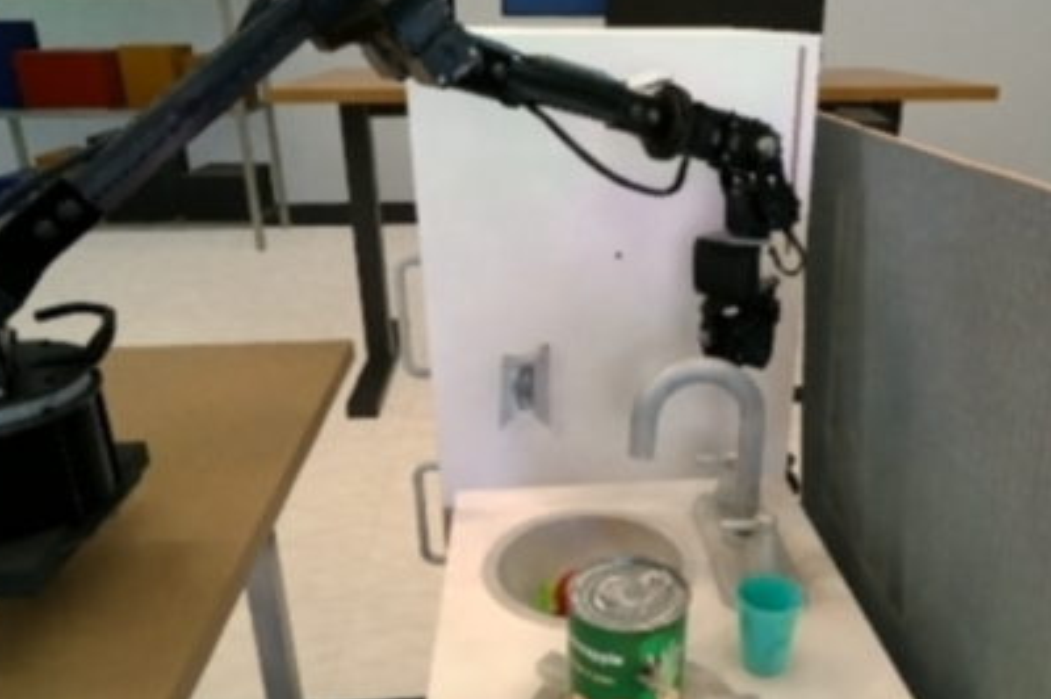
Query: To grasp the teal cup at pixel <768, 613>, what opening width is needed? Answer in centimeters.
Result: Just about 3.5 cm.
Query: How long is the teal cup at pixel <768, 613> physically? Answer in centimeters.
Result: Around 6.2 cm, longest side.
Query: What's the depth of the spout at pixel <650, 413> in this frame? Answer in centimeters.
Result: About 63.7 cm from the camera.
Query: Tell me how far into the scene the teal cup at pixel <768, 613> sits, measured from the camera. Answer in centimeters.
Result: Roughly 54.7 cm.
